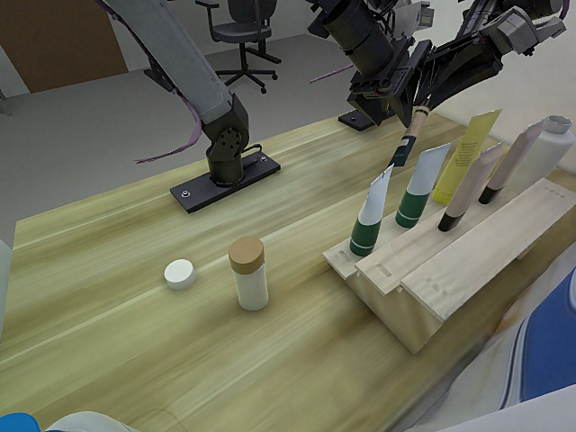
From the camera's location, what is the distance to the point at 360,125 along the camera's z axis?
71.0 centimetres

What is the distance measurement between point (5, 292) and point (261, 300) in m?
0.407

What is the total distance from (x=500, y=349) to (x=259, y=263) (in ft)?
0.784

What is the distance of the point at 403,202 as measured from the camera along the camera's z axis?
40.5 cm

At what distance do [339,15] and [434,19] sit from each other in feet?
1.680

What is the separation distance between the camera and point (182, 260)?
1.354ft

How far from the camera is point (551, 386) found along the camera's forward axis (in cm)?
16.4

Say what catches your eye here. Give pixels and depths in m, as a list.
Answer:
- beige cream tube (483, 166): 0.297 m
- beige cosmetic tube (512, 164): 0.358 m
- white container (253, 290): 0.340 m

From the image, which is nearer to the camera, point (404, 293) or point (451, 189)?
point (404, 293)

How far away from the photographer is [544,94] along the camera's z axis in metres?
0.591

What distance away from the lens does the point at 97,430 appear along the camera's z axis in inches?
7.75

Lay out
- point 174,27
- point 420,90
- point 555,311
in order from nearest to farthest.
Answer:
1. point 555,311
2. point 174,27
3. point 420,90

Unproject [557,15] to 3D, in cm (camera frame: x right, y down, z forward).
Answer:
(50.3, -37.4, 53.2)

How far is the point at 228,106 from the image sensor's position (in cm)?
43.7

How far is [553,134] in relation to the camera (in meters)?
0.452

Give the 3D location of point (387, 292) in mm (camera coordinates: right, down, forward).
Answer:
(108, 83, 310)

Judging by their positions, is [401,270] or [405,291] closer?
[405,291]

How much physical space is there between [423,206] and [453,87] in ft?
0.822
